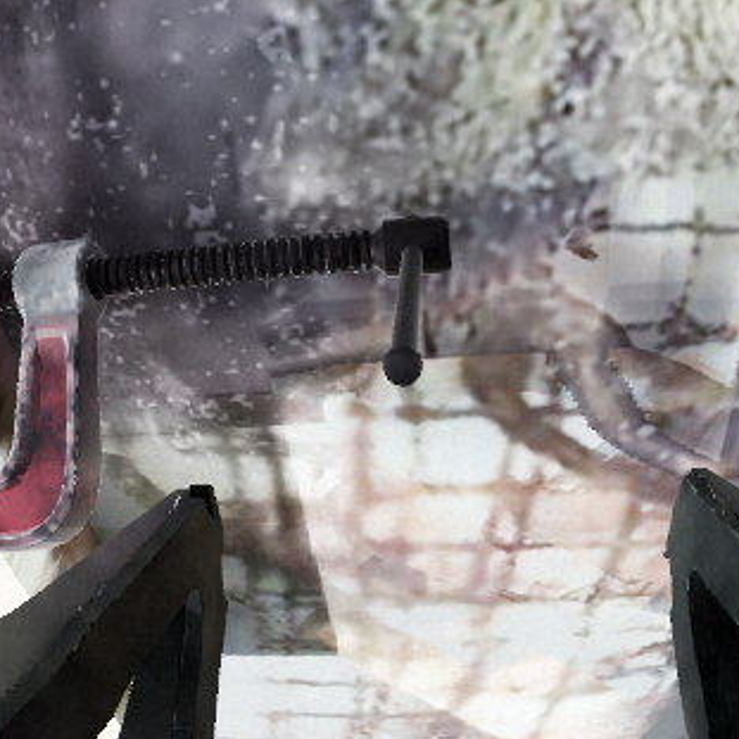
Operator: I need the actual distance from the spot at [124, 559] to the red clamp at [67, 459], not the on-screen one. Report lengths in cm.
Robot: ~8.1 centimeters
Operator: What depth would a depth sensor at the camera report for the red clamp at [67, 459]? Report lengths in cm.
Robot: About 15.1 centimeters.
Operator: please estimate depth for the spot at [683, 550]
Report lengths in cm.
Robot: About 9.0 centimeters.
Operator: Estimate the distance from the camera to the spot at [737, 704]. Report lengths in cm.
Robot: I'd say 7.8 centimeters.
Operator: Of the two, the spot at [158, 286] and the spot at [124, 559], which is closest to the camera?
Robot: That's the spot at [124, 559].
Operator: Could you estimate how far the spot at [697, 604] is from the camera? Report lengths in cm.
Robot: Depth: 8.7 centimeters.
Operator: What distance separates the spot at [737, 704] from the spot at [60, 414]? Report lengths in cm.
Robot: They're about 13.8 centimeters apart.
